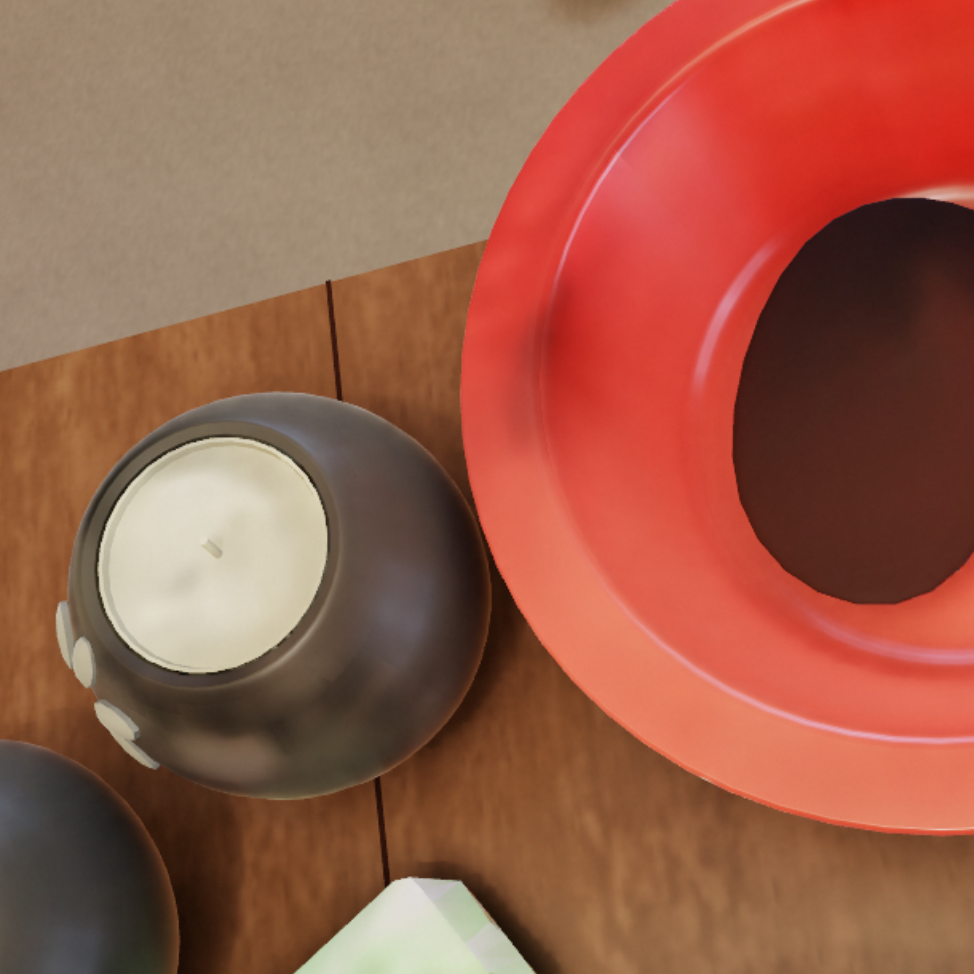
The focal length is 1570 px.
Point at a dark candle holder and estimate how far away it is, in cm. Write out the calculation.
Pixel: (393, 690)
Opposite edges: (73, 544), (483, 647)
Span in pixels = √((483 - 73)² + (647 - 544)²) = 423 px
Actual span ≈ 6.4 cm
Depth = focal length · actual span / span in pixels = 1570 · 6.4 / 423 = 23.8 cm
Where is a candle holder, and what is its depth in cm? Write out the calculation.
Pixel: (221, 551)
Opposite edges: (159, 664), (268, 447)
Span in pixels = √((268 - 159)² + (664 - 447)²) = 243 px
Actual span ≈ 3.6 cm
Depth = focal length · actual span / span in pixels = 1570 · 3.6 / 243 = 23.3 cm
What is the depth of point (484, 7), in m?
1.370
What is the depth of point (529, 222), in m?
0.253
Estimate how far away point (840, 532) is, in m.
0.251
